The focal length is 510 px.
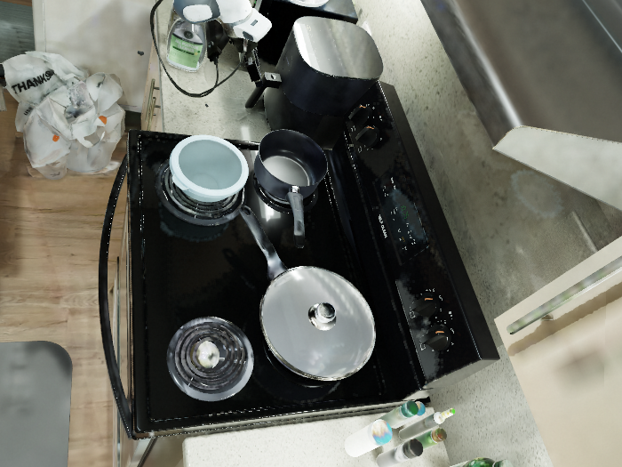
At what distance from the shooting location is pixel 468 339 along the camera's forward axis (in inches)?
39.05

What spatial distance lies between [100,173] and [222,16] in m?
1.31

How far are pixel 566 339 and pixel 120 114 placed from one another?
198.4cm

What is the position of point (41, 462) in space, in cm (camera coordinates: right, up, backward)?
(-86.0, -73.1, -163.4)

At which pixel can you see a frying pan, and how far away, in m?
(272, 262), 1.180 m

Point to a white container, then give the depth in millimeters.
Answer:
(375, 436), 1018 millimeters

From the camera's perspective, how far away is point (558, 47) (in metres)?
0.53

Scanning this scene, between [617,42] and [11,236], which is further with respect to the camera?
[11,236]

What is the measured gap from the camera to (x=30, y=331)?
6.044 feet

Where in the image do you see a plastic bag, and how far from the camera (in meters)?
[67,135], 1.978 meters

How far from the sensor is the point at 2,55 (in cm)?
246.3

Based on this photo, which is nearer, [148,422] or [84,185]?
[148,422]

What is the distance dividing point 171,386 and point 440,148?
2.719 ft

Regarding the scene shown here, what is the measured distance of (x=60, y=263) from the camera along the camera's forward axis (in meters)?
2.02

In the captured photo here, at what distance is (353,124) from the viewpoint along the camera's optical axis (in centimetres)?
138.9

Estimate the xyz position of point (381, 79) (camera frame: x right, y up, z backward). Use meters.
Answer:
(0.213, 0.464, -1.543)

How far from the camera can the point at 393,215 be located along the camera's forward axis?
121.3 cm

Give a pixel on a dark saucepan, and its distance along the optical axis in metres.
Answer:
[282,164], 1.439 metres

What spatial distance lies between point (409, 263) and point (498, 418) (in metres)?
0.37

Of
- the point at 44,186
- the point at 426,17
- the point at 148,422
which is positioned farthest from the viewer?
the point at 44,186

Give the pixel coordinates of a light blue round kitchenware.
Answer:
(221, 158)

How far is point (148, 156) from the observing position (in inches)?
51.51

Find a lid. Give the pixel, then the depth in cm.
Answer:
(331, 314), 109.6 cm
